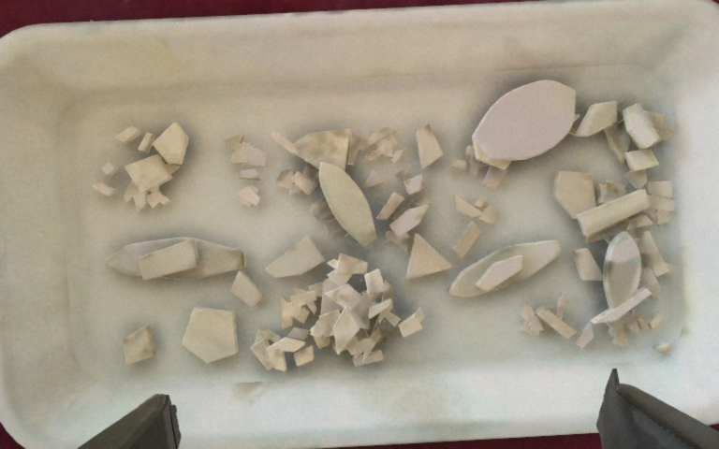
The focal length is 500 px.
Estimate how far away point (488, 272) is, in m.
0.185
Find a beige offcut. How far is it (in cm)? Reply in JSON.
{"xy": [515, 262], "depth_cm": 18.5}
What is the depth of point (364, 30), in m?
0.173
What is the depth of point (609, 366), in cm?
19.0
